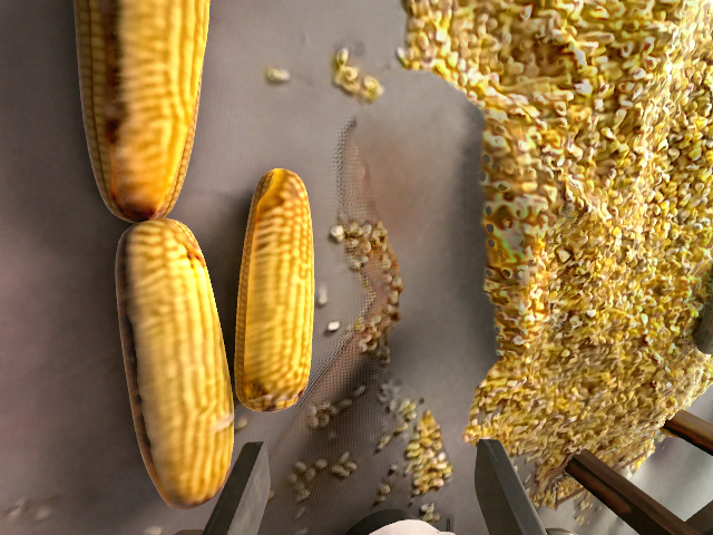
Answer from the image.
The z-distance from the camera to the low wooden stool at <630, 507> is 38.9 centimetres.
From the viewpoint of this photo, the yellow corn ear at <125, 114> is 16.4 centimetres away.
Between point <407, 444> and the low wooden stool at <630, 507>, the distance is 29.4 centimetres.
